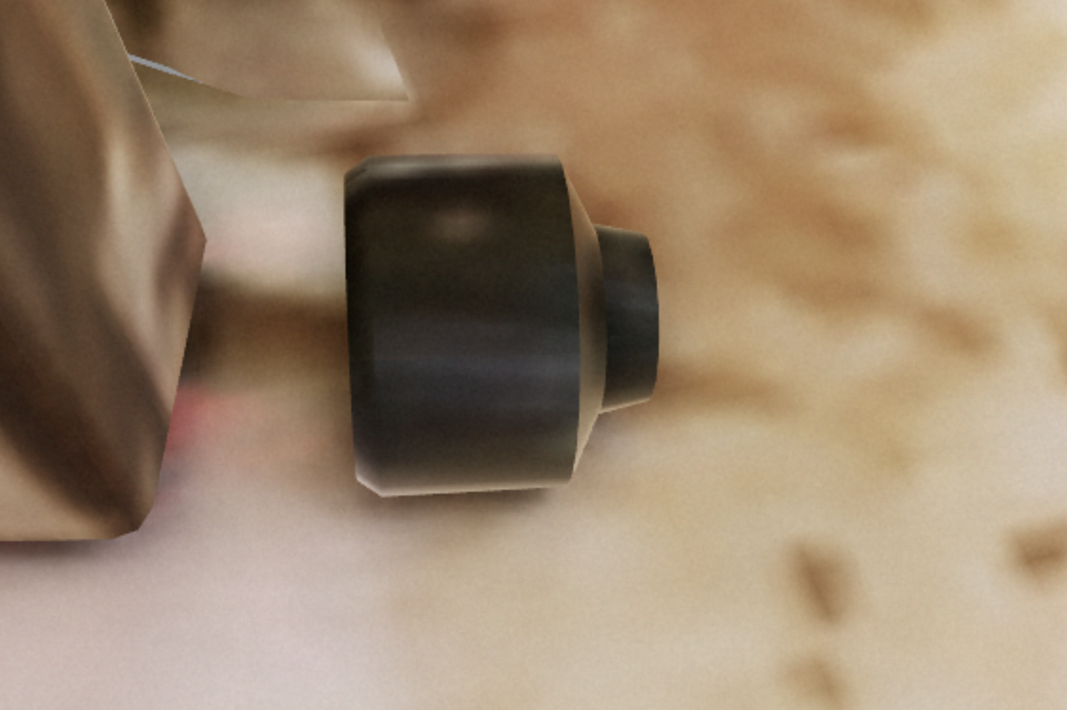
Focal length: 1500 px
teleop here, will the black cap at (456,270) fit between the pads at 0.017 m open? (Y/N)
N
